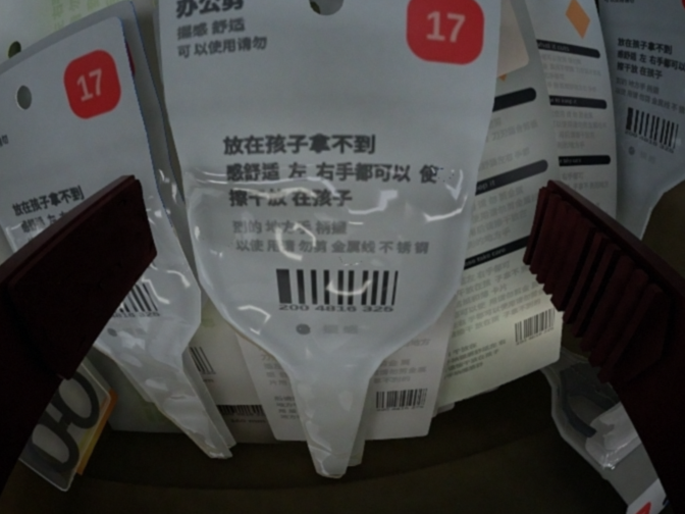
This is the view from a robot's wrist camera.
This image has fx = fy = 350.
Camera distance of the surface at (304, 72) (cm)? About 7.5 centimeters.
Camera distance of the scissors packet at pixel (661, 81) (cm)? About 11.3 centimeters.
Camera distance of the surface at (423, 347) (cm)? About 14.3 centimeters.
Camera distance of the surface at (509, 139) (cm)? About 12.0 centimeters.
